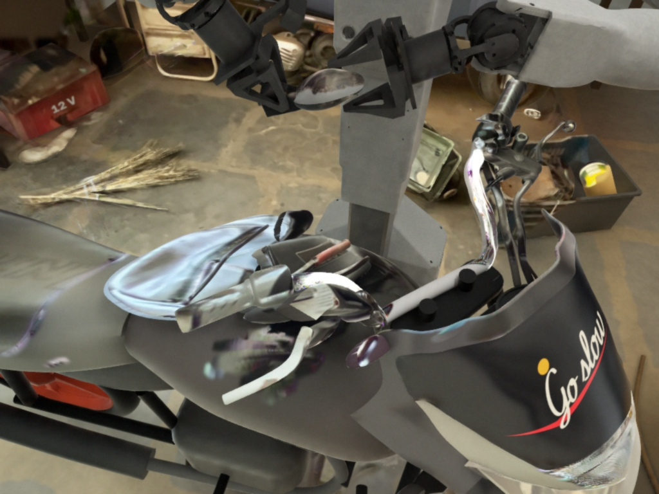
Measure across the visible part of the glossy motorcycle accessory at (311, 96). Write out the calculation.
True span ≈ 4.9 cm
Opposite edges: (306, 77), (316, 110)
Span in pixels = √((316 - 306)² + (110 - 77)²) = 34 px
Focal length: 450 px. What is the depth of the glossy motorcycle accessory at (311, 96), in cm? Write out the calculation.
Distance from the camera = focal length × true span / span in pixels = 450 × 4.9 / 34 = 64.9 cm
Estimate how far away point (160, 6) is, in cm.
53.4
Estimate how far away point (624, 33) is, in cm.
57.6
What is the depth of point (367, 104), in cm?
101.8
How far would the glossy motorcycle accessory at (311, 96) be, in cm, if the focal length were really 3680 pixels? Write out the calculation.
Distance from the camera = focal length × true span / span in pixels = 3680 × 4.9 / 34 = 530.4 cm
